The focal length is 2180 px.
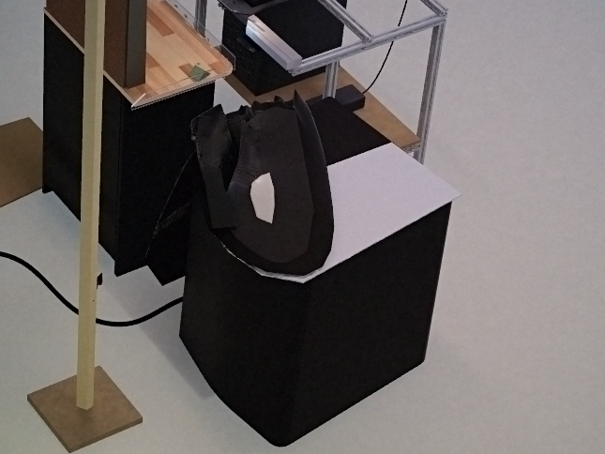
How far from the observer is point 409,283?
459.8 cm

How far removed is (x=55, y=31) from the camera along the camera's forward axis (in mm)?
4803

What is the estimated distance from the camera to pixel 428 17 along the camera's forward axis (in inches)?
194.12

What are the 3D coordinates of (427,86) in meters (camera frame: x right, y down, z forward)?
(0.291, -0.327, 5.079)

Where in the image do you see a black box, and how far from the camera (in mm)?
(313,355), 4481 mm

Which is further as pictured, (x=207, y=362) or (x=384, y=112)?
(x=384, y=112)

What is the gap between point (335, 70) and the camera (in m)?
4.828

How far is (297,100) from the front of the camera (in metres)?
4.657

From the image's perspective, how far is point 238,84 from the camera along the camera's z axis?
526.1 centimetres

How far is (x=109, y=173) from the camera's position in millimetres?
4813

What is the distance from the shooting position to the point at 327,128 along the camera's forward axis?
465.9 cm

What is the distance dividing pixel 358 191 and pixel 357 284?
19.8cm

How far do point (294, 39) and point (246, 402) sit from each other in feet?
3.270

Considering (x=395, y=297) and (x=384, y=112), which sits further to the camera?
(x=384, y=112)

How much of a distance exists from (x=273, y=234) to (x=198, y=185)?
0.218 metres

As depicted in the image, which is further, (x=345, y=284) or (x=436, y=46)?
(x=436, y=46)

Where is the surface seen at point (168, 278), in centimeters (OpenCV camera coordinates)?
(-28.8, 11.0, 468.2)

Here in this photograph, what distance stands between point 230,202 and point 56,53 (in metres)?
0.690
